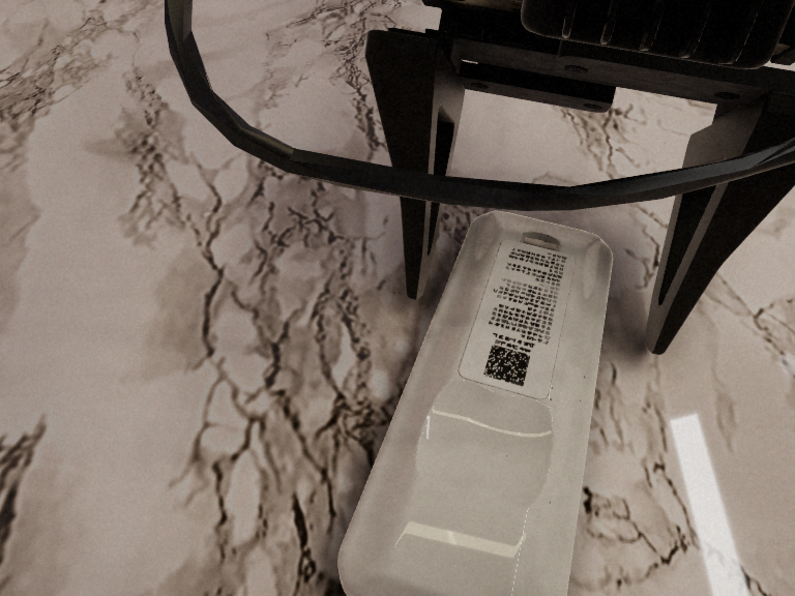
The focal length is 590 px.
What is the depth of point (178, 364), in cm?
17.7
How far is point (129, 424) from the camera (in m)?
0.163
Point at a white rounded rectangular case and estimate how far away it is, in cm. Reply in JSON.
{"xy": [503, 515], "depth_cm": 13.0}
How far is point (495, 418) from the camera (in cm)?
14.8
